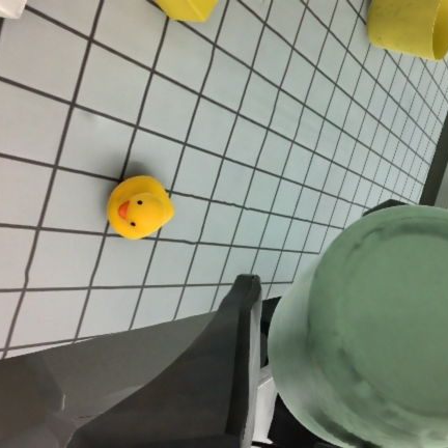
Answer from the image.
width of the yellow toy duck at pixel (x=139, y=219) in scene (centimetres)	4.4
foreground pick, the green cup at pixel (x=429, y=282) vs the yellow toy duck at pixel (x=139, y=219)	green cup
